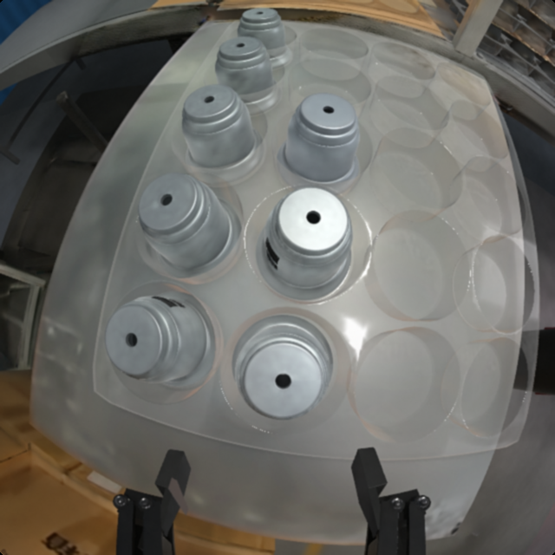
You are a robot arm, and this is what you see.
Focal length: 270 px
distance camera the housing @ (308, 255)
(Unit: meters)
Maybe 0.177 meters.
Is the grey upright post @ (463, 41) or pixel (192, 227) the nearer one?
It looks like pixel (192, 227) is nearer.
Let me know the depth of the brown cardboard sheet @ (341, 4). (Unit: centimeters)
Depth: 32.0 centimeters.
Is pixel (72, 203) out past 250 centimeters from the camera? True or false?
false
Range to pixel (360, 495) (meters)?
0.077 meters.
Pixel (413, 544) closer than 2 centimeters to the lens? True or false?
false
